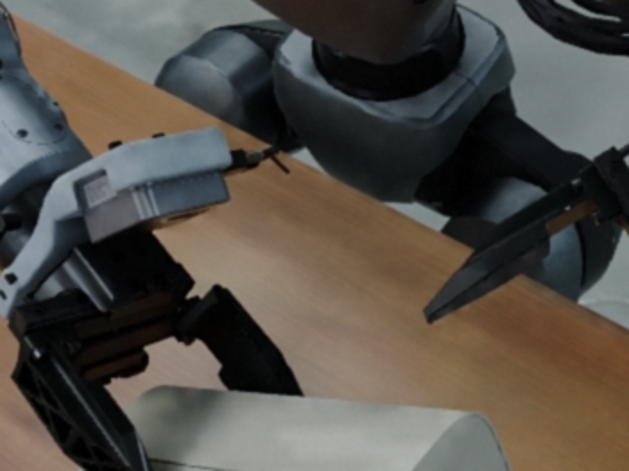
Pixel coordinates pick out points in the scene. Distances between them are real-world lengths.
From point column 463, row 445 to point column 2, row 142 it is 0.229 meters.
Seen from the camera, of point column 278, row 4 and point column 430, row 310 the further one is point column 278, row 4.
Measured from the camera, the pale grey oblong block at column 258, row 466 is 0.506 meters away.
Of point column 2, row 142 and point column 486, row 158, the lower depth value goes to point column 2, row 142.
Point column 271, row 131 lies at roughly 0.990 meters from the camera.
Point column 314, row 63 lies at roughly 0.915 meters from the camera.
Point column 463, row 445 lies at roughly 0.482 meters from the camera.
